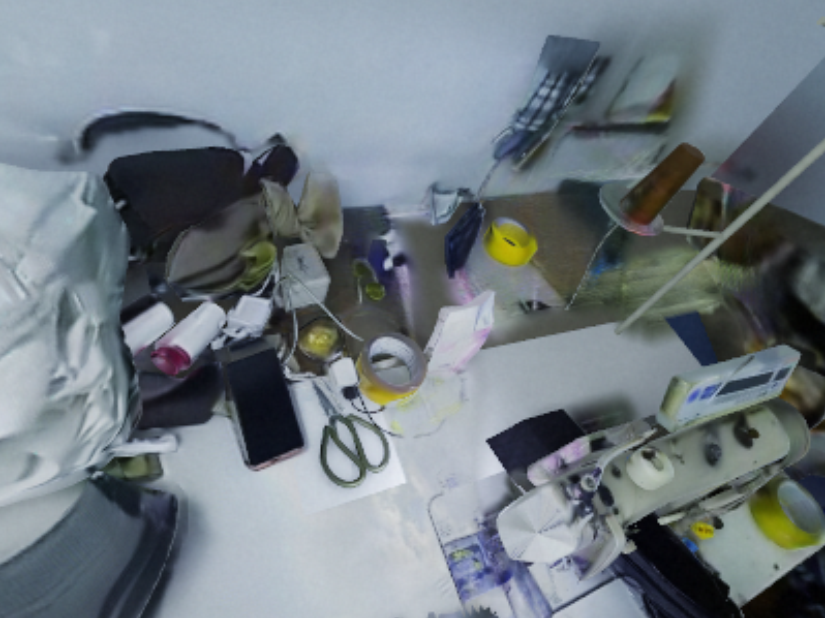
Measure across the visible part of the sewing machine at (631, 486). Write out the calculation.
Physical span ≈ 56.3 cm
Endpoints: (451, 578), (791, 405)
Span in pixels = √((791 - 451)² + (578 - 405)²) = 381 px
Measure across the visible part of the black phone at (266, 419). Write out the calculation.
Physical span ≈ 15.4 cm
Endpoints: (248, 355), (278, 458)
Span in pixels = √((278 - 248)² + (458 - 355)²) = 107 px
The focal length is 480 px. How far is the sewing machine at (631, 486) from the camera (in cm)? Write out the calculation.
Depth = focal length · physical span / span in pixels = 480 · 56.3 / 381 = 70.9 cm
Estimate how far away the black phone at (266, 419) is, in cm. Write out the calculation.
Depth = focal length · physical span / span in pixels = 480 · 15.4 / 107 = 69.1 cm
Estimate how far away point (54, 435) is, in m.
0.513
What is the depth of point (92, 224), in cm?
61.2
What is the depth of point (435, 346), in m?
0.772
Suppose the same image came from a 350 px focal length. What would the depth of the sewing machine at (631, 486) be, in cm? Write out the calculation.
Depth = focal length · physical span / span in pixels = 350 · 56.3 / 381 = 51.7 cm
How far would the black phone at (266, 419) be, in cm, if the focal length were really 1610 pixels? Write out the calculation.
Depth = focal length · physical span / span in pixels = 1610 · 15.4 / 107 = 231.7 cm
